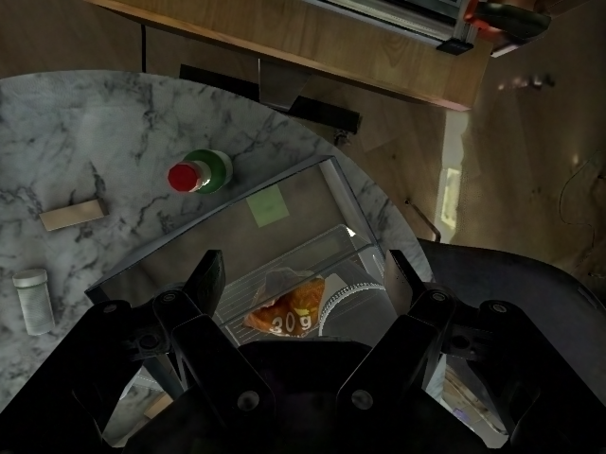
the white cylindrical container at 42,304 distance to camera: 15.6 in
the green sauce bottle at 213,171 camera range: 11.8 in
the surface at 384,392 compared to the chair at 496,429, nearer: the surface at 384,392
